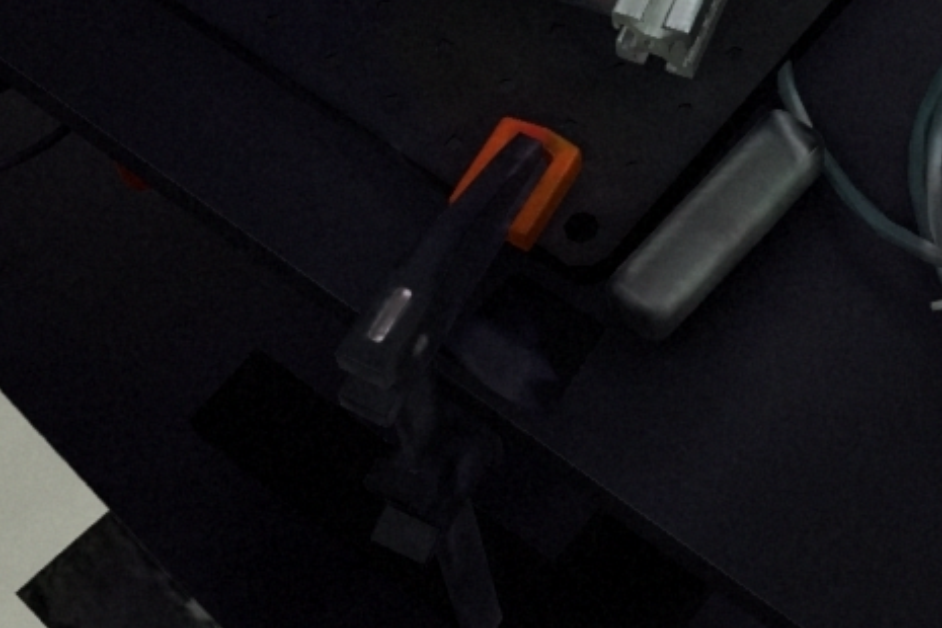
The distance from the camera to the grey rounded bar seen at 655,288 comes out to 0.696 m.
The estimated length of the grey rounded bar seen at 655,288 is 0.082 m.
Side to side, the width of the grey rounded bar seen at 655,288 is about 0.025 m.
